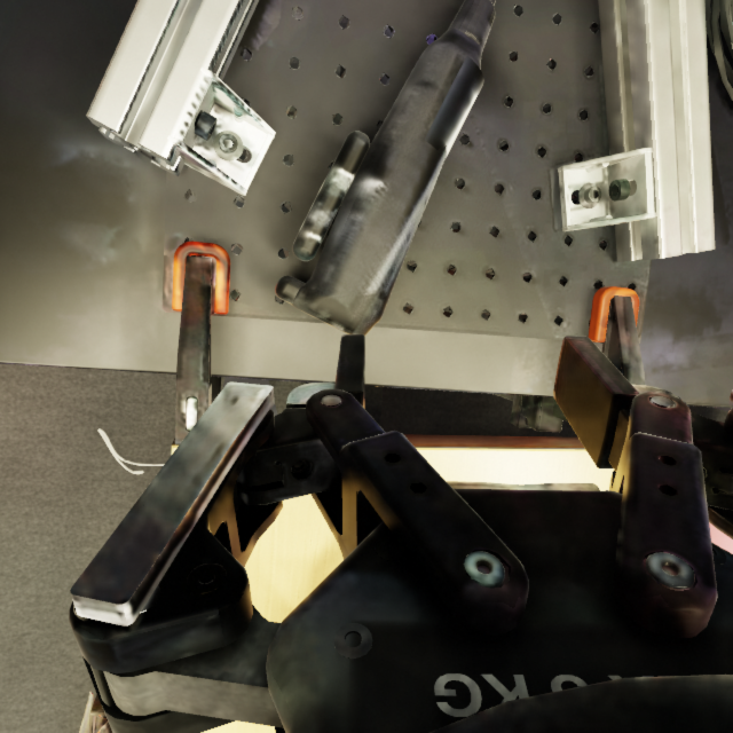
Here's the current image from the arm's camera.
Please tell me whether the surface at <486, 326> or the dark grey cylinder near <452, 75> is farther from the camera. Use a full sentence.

Looking at the surface at <486, 326> and the dark grey cylinder near <452, 75>, the one further back is the surface at <486, 326>.

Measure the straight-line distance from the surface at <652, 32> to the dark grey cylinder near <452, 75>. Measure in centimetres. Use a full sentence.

distance from the surface at <652, 32> to the dark grey cylinder near <452, 75> is roughly 11.7 centimeters

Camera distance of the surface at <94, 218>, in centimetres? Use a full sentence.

The surface at <94, 218> sits 29.0 centimeters from the camera.

